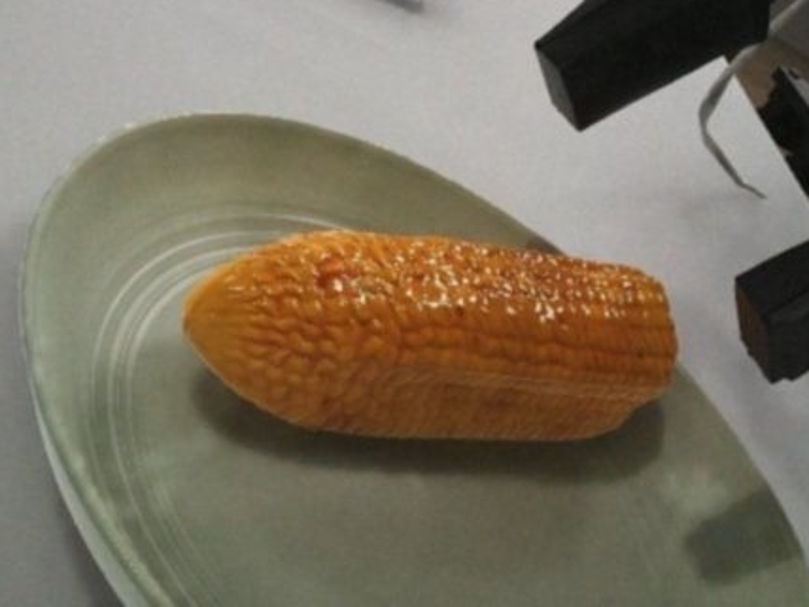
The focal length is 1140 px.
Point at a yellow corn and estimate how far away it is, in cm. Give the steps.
Location: (511, 352)
Endpoints: (423, 438), (435, 236)
Size in the image = sqrt((435 - 423)^2 + (438 - 236)^2) = 202 px
Real size ≈ 4.4 cm
Distance from the camera = focal length * real size / size in the image = 1140 * 4.4 / 202 = 24.8 cm
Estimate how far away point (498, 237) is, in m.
0.321
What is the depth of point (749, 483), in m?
0.284
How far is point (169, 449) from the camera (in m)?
0.216
